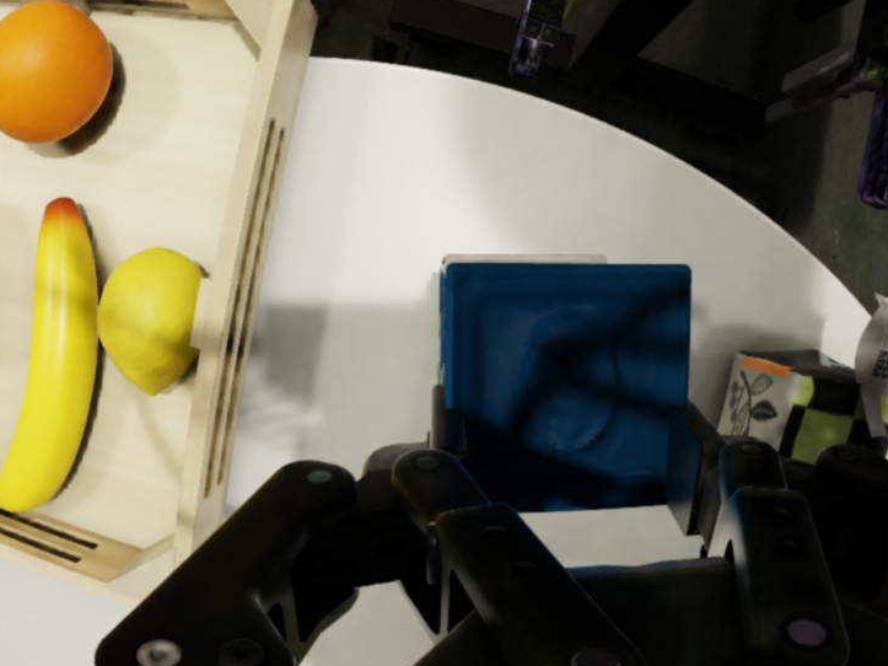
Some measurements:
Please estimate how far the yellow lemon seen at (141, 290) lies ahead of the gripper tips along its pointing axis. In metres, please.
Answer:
About 0.114 meters.
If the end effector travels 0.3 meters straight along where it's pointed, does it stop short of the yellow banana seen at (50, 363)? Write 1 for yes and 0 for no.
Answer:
0
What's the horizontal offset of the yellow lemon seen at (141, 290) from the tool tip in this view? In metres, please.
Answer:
0.153 meters to the left.
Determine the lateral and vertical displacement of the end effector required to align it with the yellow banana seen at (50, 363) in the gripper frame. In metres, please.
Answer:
0.211 meters to the left, 0.039 meters down.
